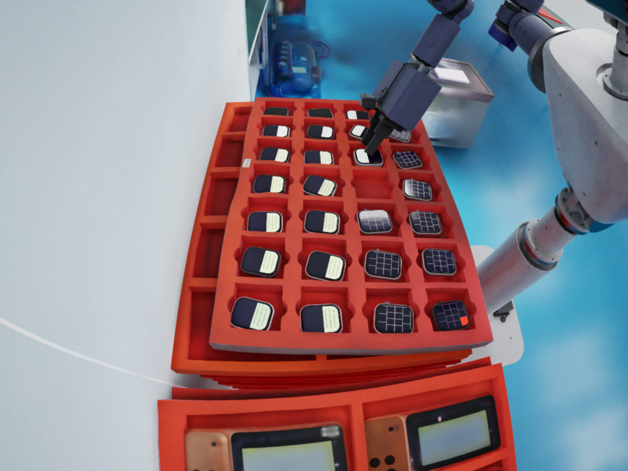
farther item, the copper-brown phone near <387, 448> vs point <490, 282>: point <490, 282>
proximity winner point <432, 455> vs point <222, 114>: point <432, 455>
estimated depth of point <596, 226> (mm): 529
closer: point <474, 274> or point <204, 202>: point <474, 274>
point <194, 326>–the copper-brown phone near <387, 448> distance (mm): 281
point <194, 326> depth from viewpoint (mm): 399
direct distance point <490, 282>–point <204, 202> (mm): 838
